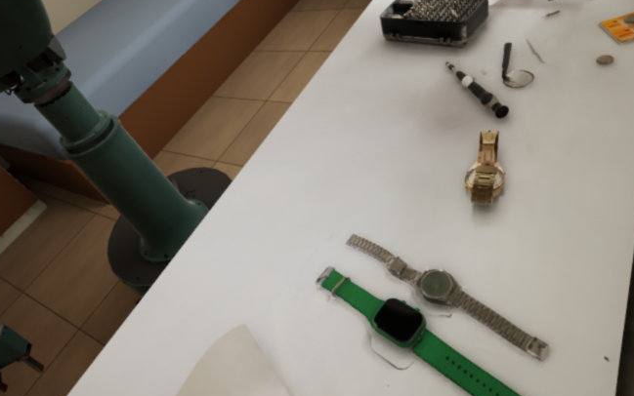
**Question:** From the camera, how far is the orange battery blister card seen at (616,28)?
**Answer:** 62.4 cm.

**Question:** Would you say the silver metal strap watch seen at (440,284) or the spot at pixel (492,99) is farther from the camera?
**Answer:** The spot at pixel (492,99).

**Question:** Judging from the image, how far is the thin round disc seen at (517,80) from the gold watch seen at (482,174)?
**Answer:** 22.7 cm.

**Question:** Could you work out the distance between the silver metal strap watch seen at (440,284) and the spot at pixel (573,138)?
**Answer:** 25.8 cm.

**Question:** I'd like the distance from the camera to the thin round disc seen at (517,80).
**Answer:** 61.5 cm.

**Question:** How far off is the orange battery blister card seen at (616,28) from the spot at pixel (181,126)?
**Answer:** 202.5 cm.

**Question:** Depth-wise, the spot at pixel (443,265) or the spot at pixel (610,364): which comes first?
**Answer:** The spot at pixel (610,364).

